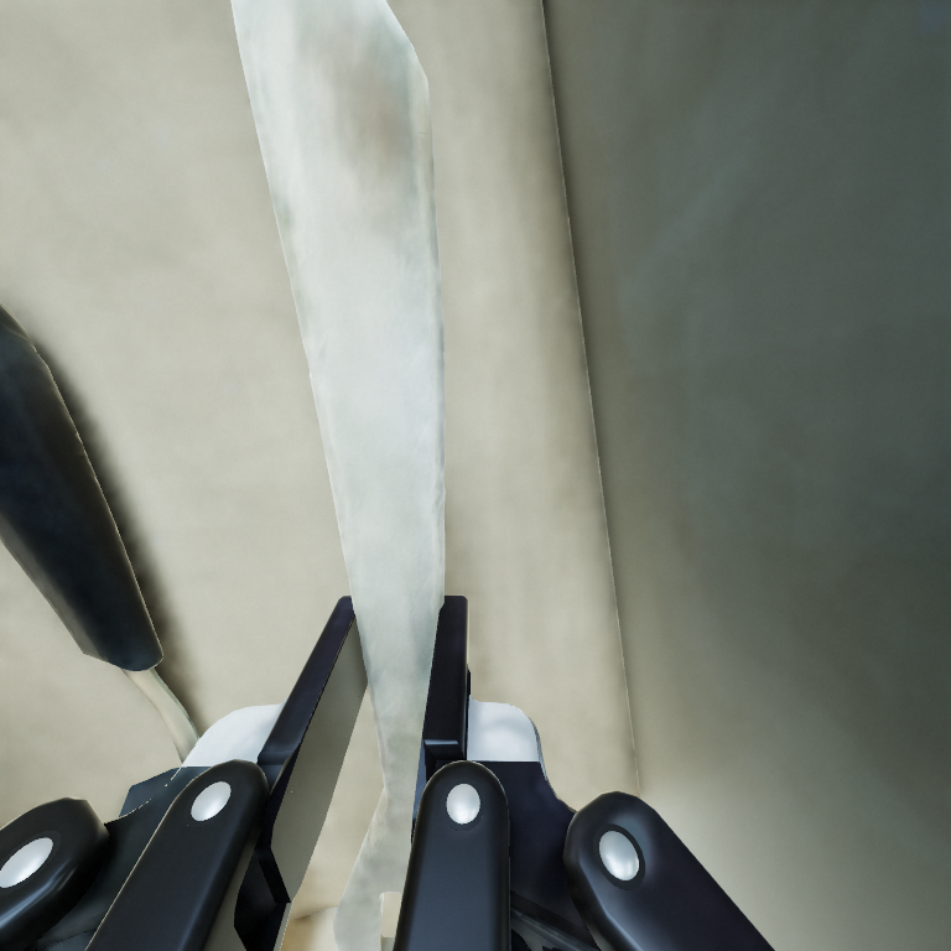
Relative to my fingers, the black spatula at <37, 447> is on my left.
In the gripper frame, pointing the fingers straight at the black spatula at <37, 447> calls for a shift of 9.8 cm to the left and 4.3 cm up.
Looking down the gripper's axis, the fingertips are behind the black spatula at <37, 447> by 1.8 cm.
